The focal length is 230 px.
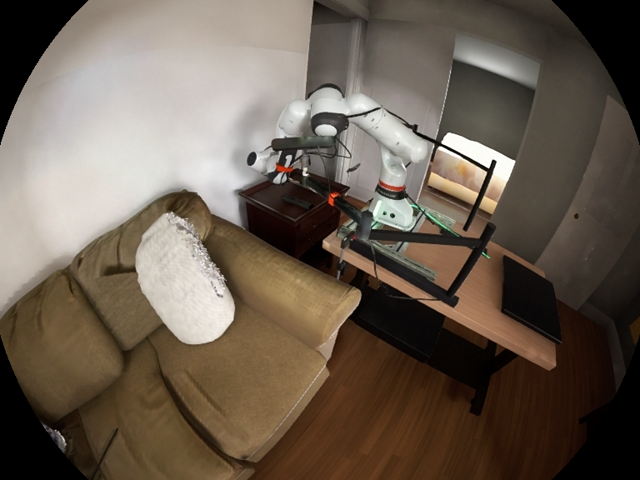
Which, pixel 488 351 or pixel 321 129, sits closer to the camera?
pixel 321 129

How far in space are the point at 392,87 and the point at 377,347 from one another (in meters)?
2.173

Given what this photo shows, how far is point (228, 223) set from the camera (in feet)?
3.094

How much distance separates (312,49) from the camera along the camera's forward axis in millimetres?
1958

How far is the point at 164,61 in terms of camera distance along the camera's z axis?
588 mm

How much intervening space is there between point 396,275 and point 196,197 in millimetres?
859

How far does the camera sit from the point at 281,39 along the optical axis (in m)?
0.985

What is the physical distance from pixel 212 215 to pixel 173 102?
1.891 ft

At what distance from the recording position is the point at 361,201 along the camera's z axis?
2648mm

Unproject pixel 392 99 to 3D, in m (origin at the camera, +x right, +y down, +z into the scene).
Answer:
(0.692, -1.332, 1.826)

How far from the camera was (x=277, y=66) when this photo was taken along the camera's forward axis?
1090 mm

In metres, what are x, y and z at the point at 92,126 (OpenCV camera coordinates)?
(-0.850, -0.426, 0.479)

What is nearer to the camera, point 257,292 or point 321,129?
point 321,129

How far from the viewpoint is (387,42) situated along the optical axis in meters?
1.518

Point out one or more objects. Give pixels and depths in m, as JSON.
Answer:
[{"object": "pillow", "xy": [197, 297], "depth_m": 0.679}, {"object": "computer", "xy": [535, 296], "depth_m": 0.671}]

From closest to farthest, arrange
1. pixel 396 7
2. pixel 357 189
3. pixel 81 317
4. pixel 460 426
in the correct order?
pixel 81 317 < pixel 460 426 < pixel 396 7 < pixel 357 189

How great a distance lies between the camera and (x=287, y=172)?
93.4cm

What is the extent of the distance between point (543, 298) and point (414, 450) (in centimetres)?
97.5
